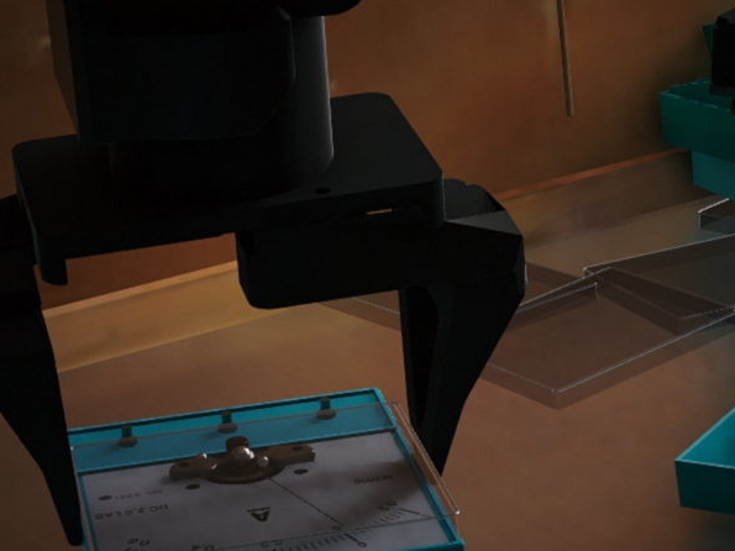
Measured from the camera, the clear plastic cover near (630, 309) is 102.2 centimetres away.
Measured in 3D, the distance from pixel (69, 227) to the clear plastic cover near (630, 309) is 44.1 centimetres.
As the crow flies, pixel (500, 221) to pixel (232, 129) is 8.0 centimetres.
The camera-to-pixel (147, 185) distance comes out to 63.1 centimetres.
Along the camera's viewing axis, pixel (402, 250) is 64.0 centimetres out.
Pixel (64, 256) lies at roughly 61.8 centimetres from the camera.
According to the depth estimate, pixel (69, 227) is 61.9 centimetres from the camera.
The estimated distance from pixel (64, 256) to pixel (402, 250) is 8.5 centimetres.
